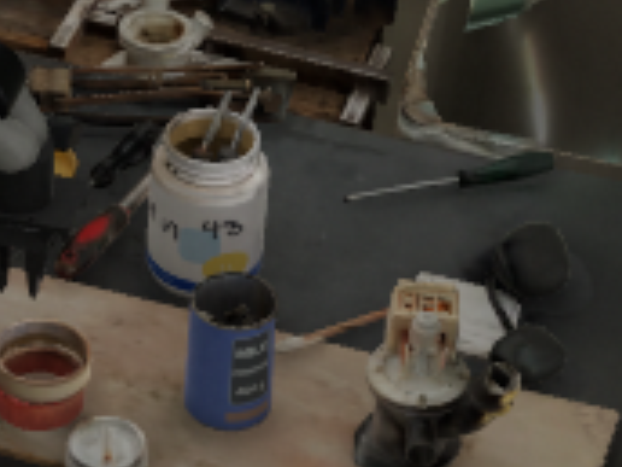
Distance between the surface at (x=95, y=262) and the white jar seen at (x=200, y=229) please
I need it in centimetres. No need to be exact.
14 centimetres
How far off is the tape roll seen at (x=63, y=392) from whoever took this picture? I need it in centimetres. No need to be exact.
192 centimetres
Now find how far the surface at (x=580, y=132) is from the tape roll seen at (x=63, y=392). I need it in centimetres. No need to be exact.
114 centimetres
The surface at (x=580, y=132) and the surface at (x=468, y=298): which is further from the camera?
the surface at (x=580, y=132)
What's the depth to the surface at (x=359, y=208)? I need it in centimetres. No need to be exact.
222 centimetres
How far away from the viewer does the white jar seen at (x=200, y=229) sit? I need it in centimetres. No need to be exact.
204 centimetres
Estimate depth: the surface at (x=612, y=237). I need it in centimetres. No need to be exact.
222 centimetres
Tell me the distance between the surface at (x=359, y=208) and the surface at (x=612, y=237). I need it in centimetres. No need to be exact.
24 centimetres
